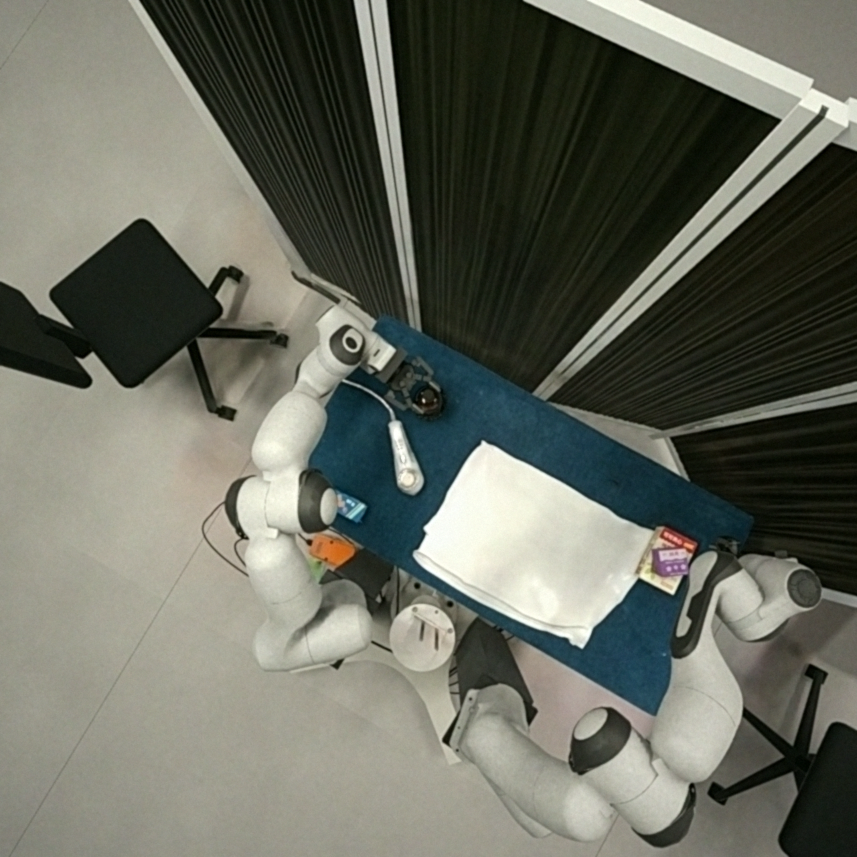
What's the actual width of the white cloth? Give it in m.
0.39 m
how long is the thing, the white cloth
Give it in m.
0.55 m
What's the depth to the white cloth? Give it in m.
1.56 m
